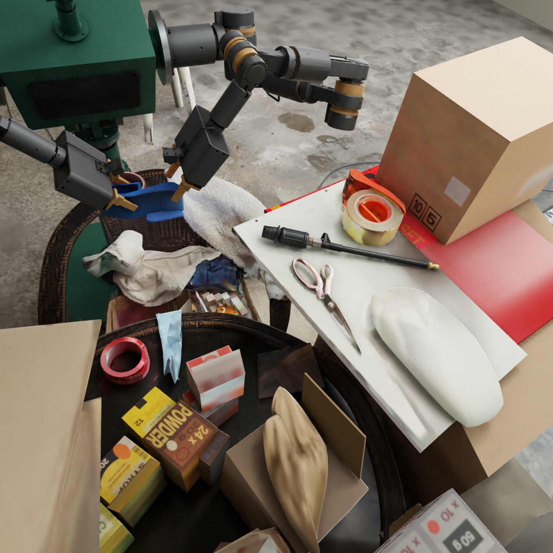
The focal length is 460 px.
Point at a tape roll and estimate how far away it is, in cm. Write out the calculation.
Pixel: (363, 204)
Edges: (350, 237), (382, 187)
Apparent size = √((382 - 350)² + (237 - 187)²) = 59 px
True size ≈ 13.9 cm
Distance from the camera = focal length · true size / apparent size = 460 · 13.9 / 59 = 108.4 cm
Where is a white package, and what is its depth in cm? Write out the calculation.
Pixel: (421, 345)
Edges: (385, 289), (495, 415)
Apparent size = √((495 - 385)² + (415 - 289)²) = 167 px
True size ≈ 28.7 cm
Distance from the camera = focal length · true size / apparent size = 460 · 28.7 / 167 = 79.1 cm
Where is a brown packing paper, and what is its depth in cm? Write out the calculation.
Pixel: (293, 432)
Edges: (269, 474), (327, 465)
Apparent size = √((327 - 269)² + (474 - 465)²) = 59 px
True size ≈ 8.9 cm
Distance from the camera = focal length · true size / apparent size = 460 · 8.9 / 59 = 69.4 cm
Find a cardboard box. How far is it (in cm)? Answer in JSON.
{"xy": [486, 150], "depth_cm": 86.1}
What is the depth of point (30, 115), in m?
1.094
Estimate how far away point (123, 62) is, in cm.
100.9
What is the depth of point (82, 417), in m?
0.708
